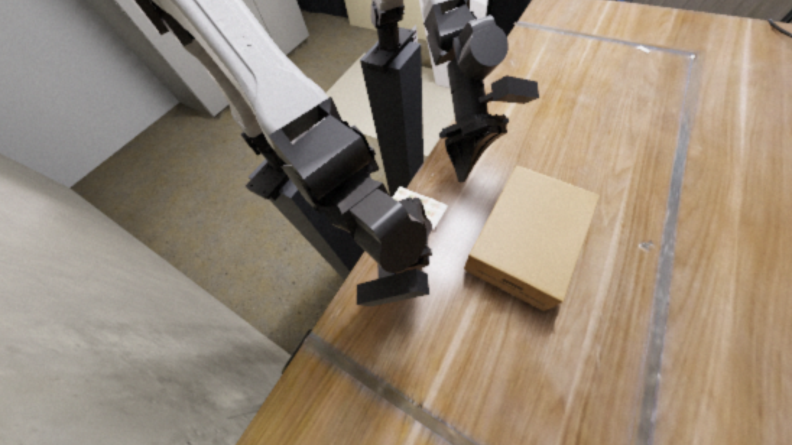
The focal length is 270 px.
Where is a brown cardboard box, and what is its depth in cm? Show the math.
Location: (549, 236)
Edge pixels: (510, 294), (553, 177)
Apparent span = √((553 - 510)² + (294 - 177)²) = 125 px
Real span ≈ 21.7 cm
Depth = focal length · real span / apparent span = 270 · 21.7 / 125 = 46.9 cm
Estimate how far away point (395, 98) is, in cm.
89.3
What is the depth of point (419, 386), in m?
0.410
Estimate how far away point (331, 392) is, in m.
0.419
